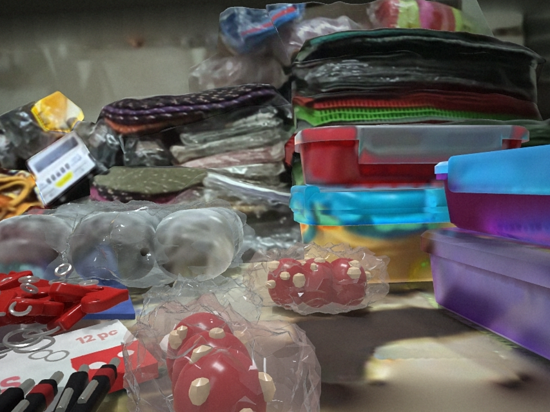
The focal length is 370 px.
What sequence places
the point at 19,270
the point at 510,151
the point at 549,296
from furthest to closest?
1. the point at 19,270
2. the point at 510,151
3. the point at 549,296

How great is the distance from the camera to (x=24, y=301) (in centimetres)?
18.8

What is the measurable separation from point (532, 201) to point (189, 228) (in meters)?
0.216

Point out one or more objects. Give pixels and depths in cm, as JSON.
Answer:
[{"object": "clear plastic bag", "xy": [309, 273], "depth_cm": 21.7}]

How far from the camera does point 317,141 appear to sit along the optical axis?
28.9 cm

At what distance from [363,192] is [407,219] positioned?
40mm

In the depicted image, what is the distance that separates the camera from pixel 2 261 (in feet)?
0.860

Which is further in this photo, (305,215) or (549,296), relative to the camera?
(305,215)

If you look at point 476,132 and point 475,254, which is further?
point 476,132

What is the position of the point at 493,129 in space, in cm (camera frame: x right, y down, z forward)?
(16.3, -5.7, 28.0)

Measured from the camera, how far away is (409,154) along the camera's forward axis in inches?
10.80

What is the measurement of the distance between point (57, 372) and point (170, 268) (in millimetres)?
145

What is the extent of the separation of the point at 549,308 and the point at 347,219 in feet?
0.456

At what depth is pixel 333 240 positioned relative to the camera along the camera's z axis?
0.948 ft

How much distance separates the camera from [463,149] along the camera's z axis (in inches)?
10.95

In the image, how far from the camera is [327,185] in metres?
0.293

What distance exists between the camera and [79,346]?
0.588 ft

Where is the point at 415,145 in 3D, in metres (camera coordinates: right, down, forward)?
(0.103, -0.045, 0.274)
